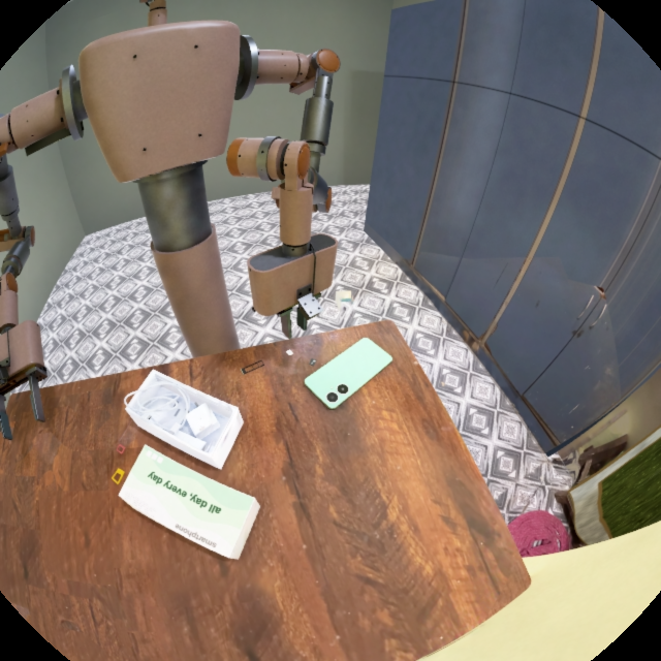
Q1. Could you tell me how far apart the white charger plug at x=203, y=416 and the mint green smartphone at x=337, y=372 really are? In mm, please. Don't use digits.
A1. two hundred forty-seven millimetres

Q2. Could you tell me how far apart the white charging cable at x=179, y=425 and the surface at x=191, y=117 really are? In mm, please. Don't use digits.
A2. five hundred forty-five millimetres

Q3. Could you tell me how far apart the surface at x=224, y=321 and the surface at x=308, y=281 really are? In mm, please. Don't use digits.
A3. four hundred seventy-six millimetres

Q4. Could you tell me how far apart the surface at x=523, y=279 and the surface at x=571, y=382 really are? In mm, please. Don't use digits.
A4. four hundred ninety-four millimetres

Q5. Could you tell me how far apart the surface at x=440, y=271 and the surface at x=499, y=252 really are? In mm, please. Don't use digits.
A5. four hundred fifty-two millimetres

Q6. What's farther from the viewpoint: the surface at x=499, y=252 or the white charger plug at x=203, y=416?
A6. the surface at x=499, y=252

